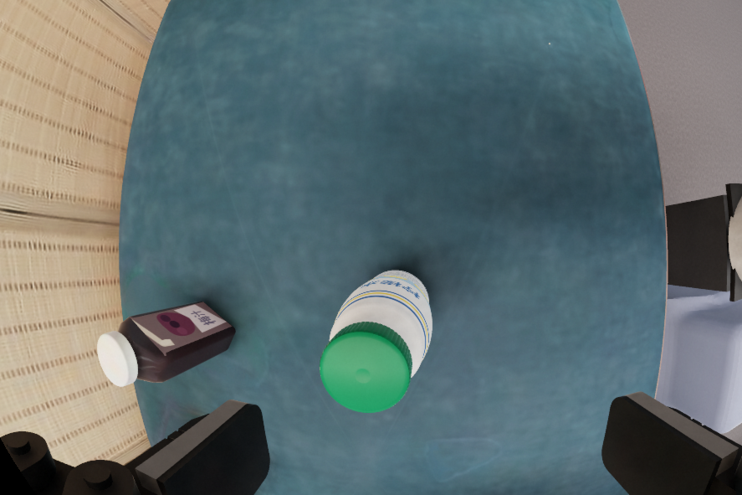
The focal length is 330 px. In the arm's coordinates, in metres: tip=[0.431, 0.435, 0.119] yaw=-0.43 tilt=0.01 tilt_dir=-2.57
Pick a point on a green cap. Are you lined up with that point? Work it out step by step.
Green cap: at (356, 382)
Going straight down, the gripper lands at: (428, 320)
Error right in the picture ~ -0.033 m
Error up in the picture ~ -0.013 m
Picture right, in the arm's axes = (cos(yaw), sin(yaw)) = (cos(-0.43), sin(-0.43)) = (0.909, -0.417)
Picture up, in the arm's axes = (-sin(yaw), cos(yaw)) = (0.417, 0.909)
Move = error right * picture right + error up * picture up = -0.033 * (0.909, -0.417) + (-0.013) * (0.417, 0.909) = (-0.035, 0.002) m
New position = tip + move = (0.431, 0.435) + (-0.035, 0.002) = (0.396, 0.437) m
Distance to move = sqrt((-0.035)**2 + 0.002**2) = 0.035 m
Lined up (within 0.02 m)? 0.035 >= 0.02, so no
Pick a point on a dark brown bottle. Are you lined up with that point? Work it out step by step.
Dark brown bottle: at (204, 331)
Going straight down, the gripper lands at: (428, 320)
Error right in the picture ~ -0.223 m
Error up in the picture ~ -0.045 m
Picture right, in the arm's axes = (cos(yaw), sin(yaw)) = (cos(-0.43), sin(-0.43)) = (0.909, -0.417)
Picture up, in the arm's axes = (-sin(yaw), cos(yaw)) = (0.417, 0.909)
Move = error right * picture right + error up * picture up = -0.223 * (0.909, -0.417) + (-0.045) * (0.417, 0.909) = (-0.221, 0.052) m
New position = tip + move = (0.431, 0.435) + (-0.221, 0.052) = (0.210, 0.487) m
Distance to move = sqrt((-0.221)**2 + 0.052**2) = 0.227 m
Lined up (within 0.02 m)? 0.227 >= 0.02, so no
